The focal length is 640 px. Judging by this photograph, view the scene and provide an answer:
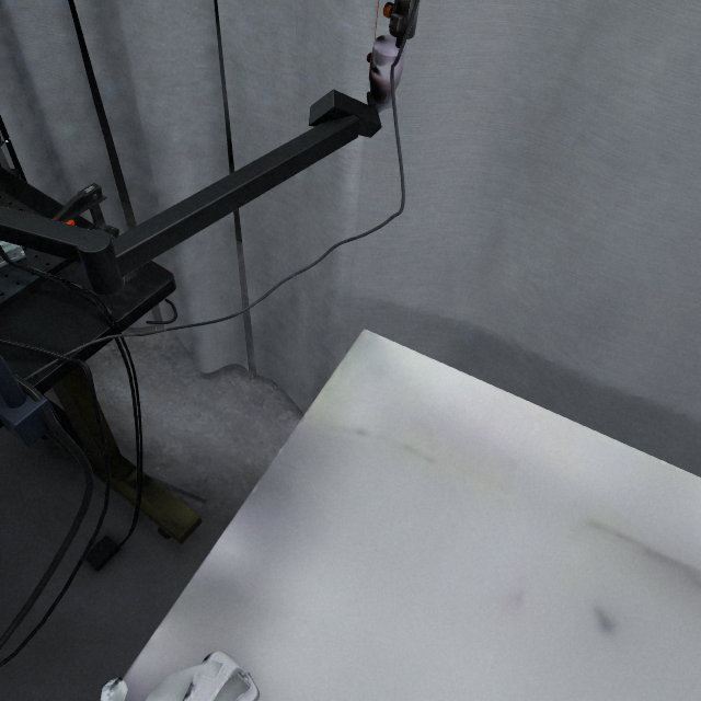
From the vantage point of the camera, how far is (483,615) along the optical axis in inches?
30.66

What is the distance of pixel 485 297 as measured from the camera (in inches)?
51.72

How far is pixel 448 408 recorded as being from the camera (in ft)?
3.150

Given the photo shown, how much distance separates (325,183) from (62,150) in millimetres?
679

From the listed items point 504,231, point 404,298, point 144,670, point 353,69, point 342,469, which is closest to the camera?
point 144,670

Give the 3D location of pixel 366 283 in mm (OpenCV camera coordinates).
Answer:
(32, -134, 1281)

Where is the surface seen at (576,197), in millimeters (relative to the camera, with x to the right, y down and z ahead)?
(368, -249, 1046)

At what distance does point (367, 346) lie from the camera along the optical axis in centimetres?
102.3

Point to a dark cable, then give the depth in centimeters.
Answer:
[90,487], 91.8 centimeters

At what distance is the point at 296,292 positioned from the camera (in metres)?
1.456

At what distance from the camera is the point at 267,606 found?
0.770 m

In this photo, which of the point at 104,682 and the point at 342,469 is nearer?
the point at 342,469

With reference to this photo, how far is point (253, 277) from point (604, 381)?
0.809m

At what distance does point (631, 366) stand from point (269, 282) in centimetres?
79.8

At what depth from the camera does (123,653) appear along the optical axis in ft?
4.601

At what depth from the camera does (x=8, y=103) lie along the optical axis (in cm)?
142.0

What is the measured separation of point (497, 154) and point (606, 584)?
0.679 meters

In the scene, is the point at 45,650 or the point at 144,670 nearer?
the point at 144,670
